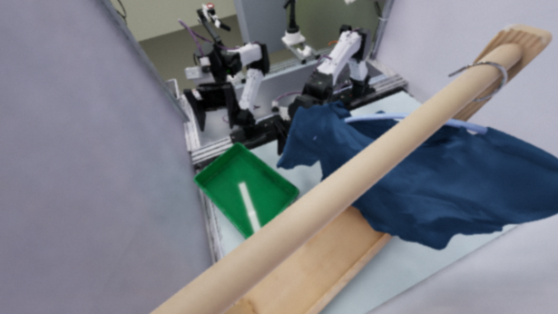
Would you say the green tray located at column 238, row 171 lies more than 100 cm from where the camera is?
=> No
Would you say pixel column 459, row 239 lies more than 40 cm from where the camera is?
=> Yes
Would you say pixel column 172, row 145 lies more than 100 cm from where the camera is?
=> No
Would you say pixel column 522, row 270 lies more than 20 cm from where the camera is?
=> Yes
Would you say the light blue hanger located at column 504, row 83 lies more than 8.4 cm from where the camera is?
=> Yes
